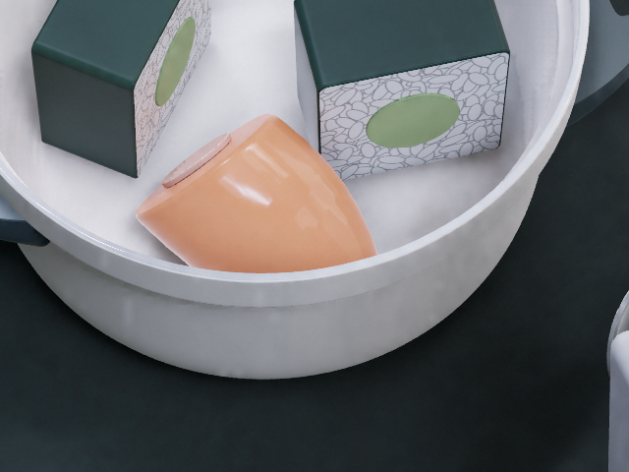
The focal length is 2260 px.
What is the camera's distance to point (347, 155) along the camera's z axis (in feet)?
1.436

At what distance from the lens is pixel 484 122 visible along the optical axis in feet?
1.438

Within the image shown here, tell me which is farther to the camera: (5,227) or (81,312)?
(81,312)

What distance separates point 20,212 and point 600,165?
0.412ft

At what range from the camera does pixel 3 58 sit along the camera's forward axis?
44.2 cm

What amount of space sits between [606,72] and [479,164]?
4.9 centimetres

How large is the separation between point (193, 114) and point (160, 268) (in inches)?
3.28

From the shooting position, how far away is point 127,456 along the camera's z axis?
16.60 inches

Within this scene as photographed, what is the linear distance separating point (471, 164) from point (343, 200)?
3.8cm

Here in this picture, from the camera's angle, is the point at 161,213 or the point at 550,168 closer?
the point at 161,213

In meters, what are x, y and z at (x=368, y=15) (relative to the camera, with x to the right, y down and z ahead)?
(0.010, -0.041, 0.421)

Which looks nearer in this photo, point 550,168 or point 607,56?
point 607,56

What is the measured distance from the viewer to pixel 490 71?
422mm

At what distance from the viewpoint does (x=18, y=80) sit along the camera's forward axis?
0.451 meters

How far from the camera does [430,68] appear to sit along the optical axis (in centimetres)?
41.7

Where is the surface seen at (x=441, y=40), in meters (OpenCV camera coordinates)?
(0.024, -0.036, 0.418)

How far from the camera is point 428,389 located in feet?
1.407

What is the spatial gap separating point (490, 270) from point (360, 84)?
0.144ft

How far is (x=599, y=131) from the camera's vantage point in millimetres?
457

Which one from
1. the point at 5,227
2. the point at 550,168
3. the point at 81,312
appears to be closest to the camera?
the point at 5,227

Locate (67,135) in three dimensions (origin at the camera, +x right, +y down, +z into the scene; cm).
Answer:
(-4.8, -2.0, 44.0)

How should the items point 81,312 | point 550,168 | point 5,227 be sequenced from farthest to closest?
point 550,168, point 81,312, point 5,227

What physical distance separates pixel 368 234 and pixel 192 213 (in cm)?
3.5
